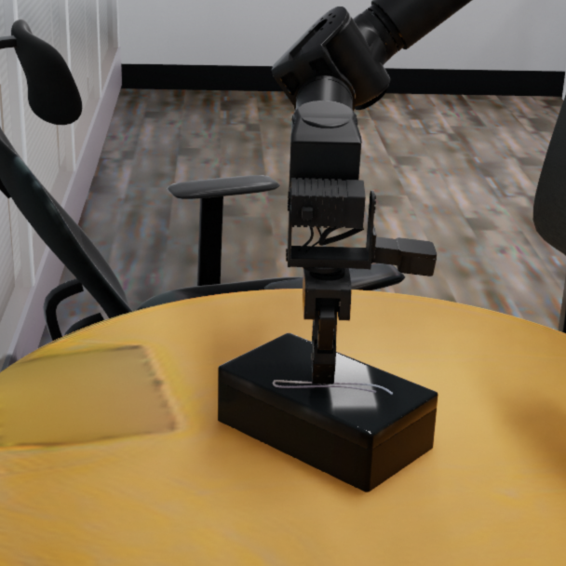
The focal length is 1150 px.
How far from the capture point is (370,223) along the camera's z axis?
1.32 m

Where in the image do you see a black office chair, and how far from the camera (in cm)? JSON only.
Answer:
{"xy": [61, 104], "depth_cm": 183.6}

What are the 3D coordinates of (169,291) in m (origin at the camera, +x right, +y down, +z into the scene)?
(-0.241, 0.019, 2.444)

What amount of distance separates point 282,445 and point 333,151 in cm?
36.9

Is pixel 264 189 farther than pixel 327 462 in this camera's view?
Yes

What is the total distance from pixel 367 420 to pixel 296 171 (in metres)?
0.30

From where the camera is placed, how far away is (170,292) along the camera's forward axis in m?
2.43

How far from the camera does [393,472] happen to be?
137.6 cm

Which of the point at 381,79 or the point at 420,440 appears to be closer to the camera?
the point at 420,440

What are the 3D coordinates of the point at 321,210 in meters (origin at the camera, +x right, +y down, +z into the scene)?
(0.044, -0.082, 1.305)

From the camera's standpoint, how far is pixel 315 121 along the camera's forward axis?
1.34 meters

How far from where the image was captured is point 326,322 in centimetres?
133.2

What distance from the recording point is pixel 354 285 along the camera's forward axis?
1925mm

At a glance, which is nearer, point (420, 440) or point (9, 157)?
point (420, 440)

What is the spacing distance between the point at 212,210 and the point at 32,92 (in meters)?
0.59

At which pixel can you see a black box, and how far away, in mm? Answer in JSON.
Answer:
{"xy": [361, 435], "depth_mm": 1320}

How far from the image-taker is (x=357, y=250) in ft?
4.45

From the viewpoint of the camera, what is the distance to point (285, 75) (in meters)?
1.54

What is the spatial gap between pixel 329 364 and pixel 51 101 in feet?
2.49
